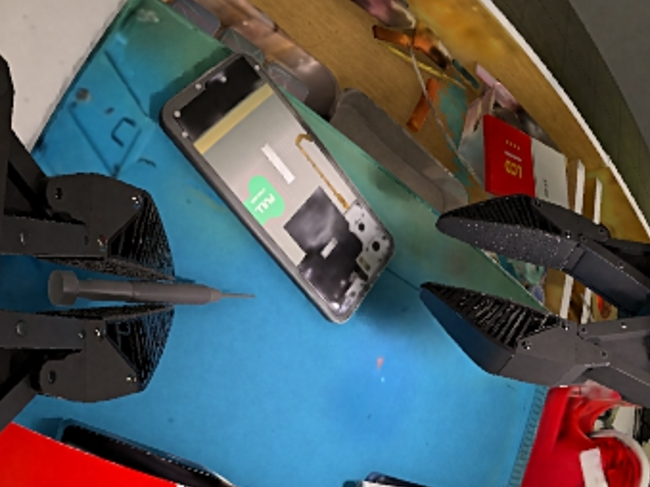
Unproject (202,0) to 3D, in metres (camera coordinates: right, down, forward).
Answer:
(-0.094, -0.189, 0.334)

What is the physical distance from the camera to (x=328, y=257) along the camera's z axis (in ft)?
0.884

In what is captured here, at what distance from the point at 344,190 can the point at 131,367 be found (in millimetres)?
173

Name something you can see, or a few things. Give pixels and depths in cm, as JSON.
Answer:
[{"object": "grey screwdriver", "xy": [162, 292], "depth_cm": 18.9}, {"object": "open silver smartphone", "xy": [305, 196], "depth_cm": 26.5}, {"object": "red tape dispenser", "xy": [576, 464], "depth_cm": 35.8}]

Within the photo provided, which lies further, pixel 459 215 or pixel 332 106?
pixel 332 106

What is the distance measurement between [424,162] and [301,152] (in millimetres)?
220

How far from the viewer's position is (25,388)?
0.096 meters

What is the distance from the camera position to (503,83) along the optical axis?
0.522 metres

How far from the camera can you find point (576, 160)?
0.586 metres

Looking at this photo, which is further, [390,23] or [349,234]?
[390,23]

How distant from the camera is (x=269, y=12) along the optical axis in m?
0.385

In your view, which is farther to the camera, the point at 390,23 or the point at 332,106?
the point at 390,23

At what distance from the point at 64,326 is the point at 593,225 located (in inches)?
10.13

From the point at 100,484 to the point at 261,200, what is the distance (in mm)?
157

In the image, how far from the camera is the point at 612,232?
723mm

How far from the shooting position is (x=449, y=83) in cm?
52.4

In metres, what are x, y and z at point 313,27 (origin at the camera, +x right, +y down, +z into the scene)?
(-0.010, -0.197, 0.412)

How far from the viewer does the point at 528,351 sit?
0.197 meters
